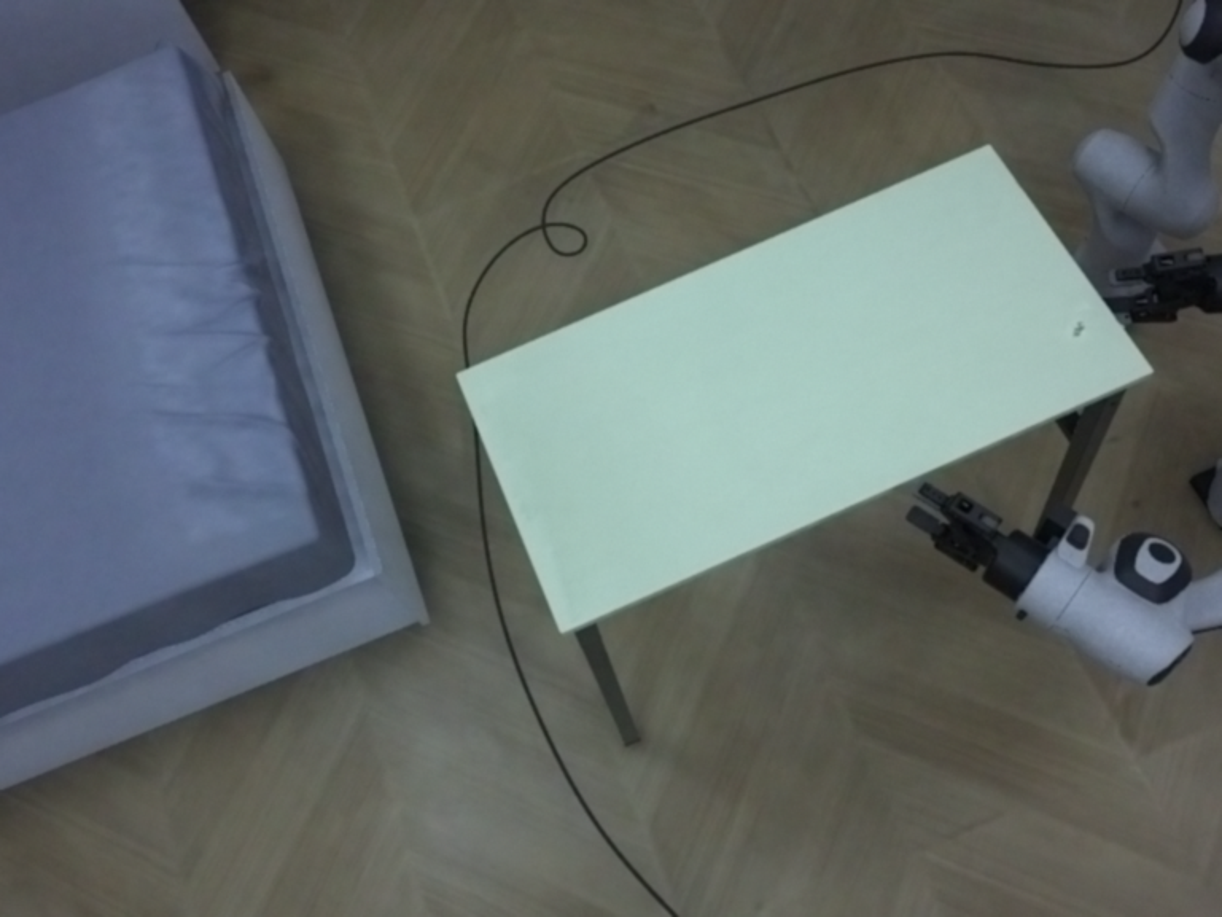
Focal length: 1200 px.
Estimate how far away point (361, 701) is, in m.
2.224
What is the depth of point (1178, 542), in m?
2.142
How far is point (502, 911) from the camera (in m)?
2.036
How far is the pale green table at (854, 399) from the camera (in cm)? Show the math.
Actual size ≈ 79.4 cm
Endpoints: (533, 565), (1087, 280)
Size in the image = sqrt((1087 - 533)^2 + (565 - 280)^2) = 623 px
Depth = focal length * actual size / size in the image = 1200 * 79.4 / 623 = 152.9 cm
